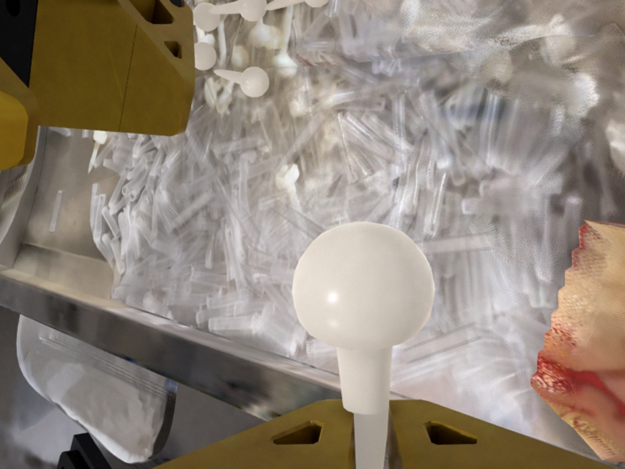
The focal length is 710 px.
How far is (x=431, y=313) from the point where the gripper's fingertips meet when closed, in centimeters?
21.9

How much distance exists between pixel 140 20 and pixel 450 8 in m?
0.160

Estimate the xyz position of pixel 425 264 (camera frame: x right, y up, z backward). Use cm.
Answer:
(1.2, -0.3, -7.6)

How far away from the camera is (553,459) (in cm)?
7.2

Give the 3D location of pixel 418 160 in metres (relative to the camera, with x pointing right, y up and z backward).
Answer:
(0.047, 0.033, -0.313)

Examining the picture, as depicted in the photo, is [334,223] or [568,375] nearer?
[568,375]

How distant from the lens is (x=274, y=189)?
379mm

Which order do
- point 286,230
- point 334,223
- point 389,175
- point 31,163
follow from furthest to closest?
point 31,163, point 286,230, point 334,223, point 389,175

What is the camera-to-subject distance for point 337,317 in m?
0.073

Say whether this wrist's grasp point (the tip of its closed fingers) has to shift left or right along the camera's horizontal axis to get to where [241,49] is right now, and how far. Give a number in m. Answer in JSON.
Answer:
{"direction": "left", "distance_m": 0.047}

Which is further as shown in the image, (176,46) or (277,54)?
(277,54)

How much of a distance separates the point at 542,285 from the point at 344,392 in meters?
0.210

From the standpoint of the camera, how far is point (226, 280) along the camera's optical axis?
416 millimetres

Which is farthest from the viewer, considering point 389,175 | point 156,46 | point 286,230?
point 286,230

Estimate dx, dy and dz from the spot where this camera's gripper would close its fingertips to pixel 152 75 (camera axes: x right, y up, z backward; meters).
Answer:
(-0.048, 0.066, -0.084)

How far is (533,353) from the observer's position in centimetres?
27.5

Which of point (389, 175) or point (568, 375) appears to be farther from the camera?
point (389, 175)

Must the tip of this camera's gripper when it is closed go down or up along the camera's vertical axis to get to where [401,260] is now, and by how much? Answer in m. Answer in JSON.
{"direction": "up", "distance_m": 0.023}

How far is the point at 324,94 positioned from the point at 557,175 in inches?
5.10

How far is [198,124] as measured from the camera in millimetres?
428

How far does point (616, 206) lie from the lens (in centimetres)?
25.0

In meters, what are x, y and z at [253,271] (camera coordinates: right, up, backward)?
(-0.033, -0.021, -0.397)

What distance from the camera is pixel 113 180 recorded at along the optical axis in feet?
1.780

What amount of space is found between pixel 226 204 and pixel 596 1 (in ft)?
0.761

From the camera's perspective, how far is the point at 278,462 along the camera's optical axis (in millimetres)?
74

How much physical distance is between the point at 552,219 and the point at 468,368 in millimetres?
72

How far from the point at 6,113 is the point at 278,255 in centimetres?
25.0
